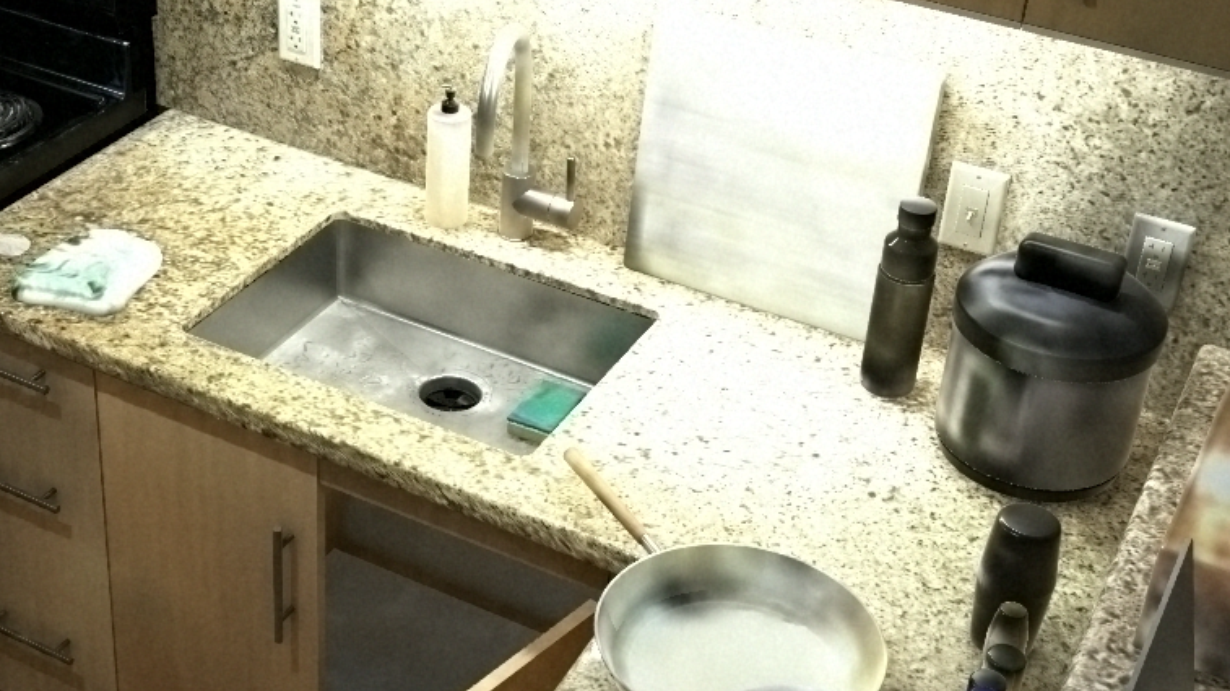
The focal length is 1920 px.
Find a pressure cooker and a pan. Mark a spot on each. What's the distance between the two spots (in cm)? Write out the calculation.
Pressure cooker: at (991, 325), depth ≈ 217.7 cm
Pan: at (663, 643), depth ≈ 201.4 cm
Offset across the image ≈ 51.0 cm
Depth offset = 217.7 - 201.4 = 16.3 cm
Total distance = sqrt(offset across the image^2 + depth offset^2) = sqrt(51.0^2 + 16.3^2) = 53.5 cm
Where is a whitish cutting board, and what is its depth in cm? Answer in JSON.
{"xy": [736, 114], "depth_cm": 249.9}
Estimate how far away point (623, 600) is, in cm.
202.8
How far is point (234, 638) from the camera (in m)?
2.64
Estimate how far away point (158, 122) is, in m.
3.02
